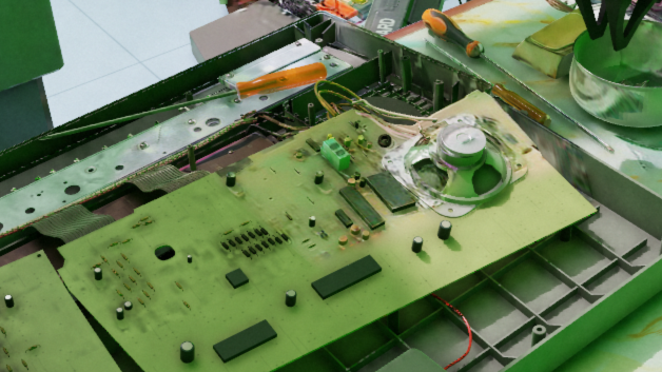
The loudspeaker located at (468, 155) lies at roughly 94 cm from the camera.
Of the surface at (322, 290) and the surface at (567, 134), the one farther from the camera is the surface at (567, 134).
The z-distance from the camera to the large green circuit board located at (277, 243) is 90 cm.
